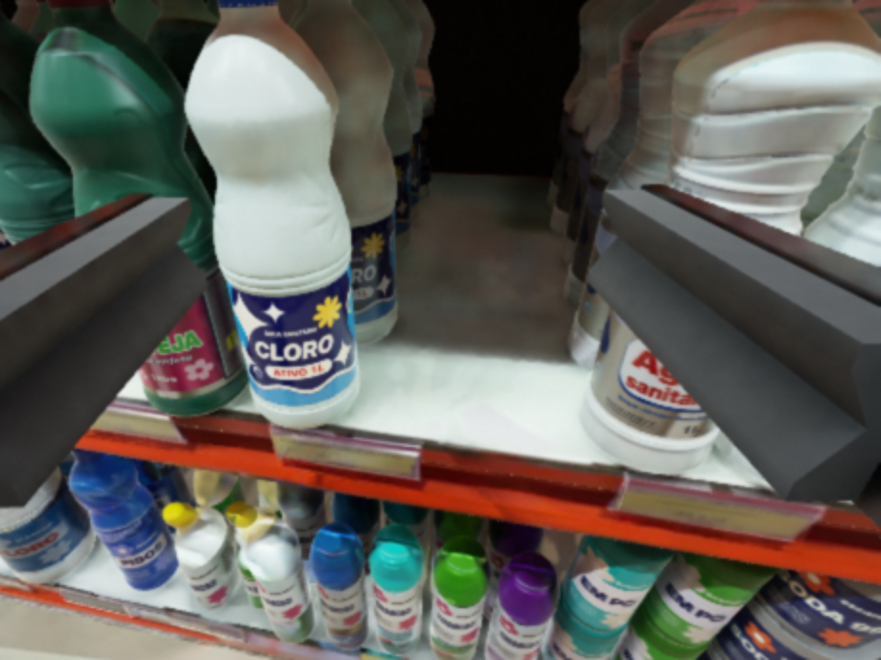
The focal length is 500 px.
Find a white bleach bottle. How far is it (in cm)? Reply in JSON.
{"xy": [286, 125], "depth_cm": 22.5}
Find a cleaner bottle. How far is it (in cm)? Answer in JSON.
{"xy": [461, 647], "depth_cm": 52.2}
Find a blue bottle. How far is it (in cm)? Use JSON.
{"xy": [131, 522], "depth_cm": 58.1}
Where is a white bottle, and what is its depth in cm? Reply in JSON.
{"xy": [202, 542], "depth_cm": 56.1}
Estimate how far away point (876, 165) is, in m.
0.217
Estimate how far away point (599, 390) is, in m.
0.308
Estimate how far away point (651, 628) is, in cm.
45.7
